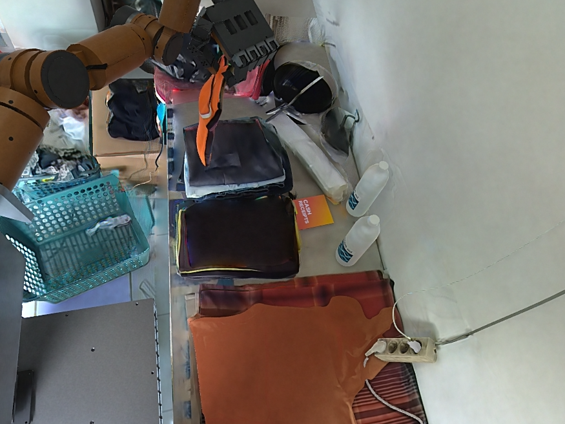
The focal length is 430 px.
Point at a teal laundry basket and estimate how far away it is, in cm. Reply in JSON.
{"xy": [99, 247], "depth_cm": 211.0}
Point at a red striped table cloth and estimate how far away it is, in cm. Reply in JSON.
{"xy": [218, 301], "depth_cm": 127.6}
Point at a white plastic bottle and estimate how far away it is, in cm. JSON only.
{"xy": [365, 190], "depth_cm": 137.6}
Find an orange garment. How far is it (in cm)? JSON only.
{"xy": [213, 108], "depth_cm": 105.7}
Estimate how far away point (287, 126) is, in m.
1.53
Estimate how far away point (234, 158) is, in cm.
131.4
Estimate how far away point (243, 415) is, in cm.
113.5
